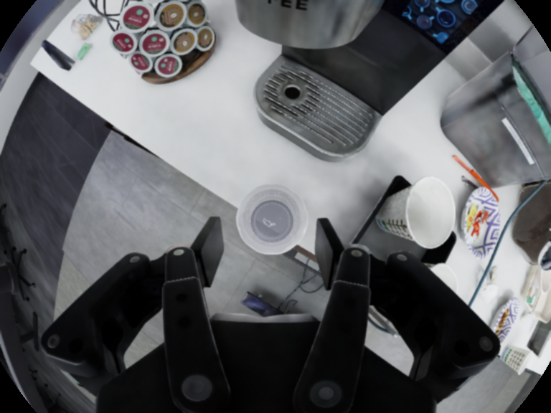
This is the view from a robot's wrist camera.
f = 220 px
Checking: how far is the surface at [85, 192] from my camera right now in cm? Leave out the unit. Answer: 118.3
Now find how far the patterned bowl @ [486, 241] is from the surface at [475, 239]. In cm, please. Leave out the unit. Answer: 3.3
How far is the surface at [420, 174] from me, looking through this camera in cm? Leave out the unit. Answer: 34.2
